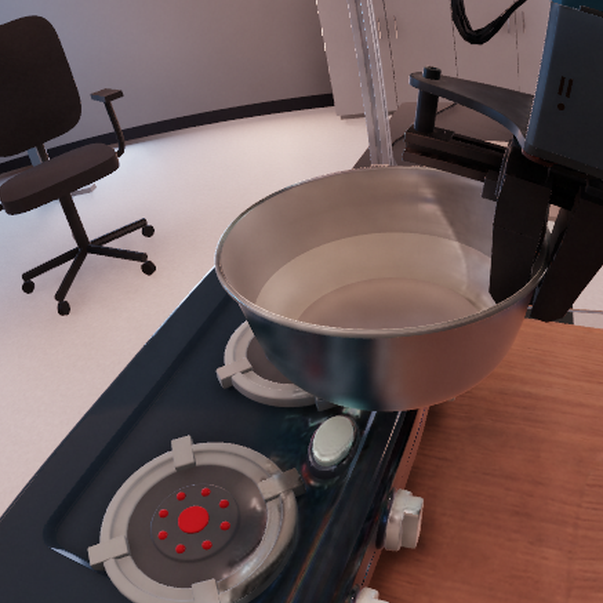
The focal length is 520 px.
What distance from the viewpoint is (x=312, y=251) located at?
9.48 inches

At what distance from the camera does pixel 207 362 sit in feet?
0.919

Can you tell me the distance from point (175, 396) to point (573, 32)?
0.235 metres

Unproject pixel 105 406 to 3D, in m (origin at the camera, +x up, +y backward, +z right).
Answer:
(-0.054, -0.256, -0.102)

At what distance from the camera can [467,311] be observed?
21.5 centimetres

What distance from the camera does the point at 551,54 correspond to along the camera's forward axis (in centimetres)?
9.4

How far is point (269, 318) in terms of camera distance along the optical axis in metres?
0.150

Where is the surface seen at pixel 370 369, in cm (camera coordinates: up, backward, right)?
(-1.9, -15.1, 2.0)

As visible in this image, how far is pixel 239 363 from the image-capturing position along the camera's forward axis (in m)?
0.264

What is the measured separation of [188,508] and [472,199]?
0.174 m

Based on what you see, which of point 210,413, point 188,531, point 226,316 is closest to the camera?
point 188,531

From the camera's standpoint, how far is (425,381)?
0.155 m

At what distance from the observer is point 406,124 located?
0.733 meters

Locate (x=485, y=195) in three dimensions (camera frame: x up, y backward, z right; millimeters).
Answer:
(32, -149, 55)

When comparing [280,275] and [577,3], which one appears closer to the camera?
[577,3]

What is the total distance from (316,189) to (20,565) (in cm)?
21.0

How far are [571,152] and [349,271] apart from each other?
0.489 feet

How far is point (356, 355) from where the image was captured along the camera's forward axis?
14.8 cm

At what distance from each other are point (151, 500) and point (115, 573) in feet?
0.124

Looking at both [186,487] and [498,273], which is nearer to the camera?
[498,273]

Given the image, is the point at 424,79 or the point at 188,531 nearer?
the point at 424,79

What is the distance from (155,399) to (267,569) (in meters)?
0.121

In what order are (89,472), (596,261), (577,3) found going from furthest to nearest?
(89,472), (596,261), (577,3)
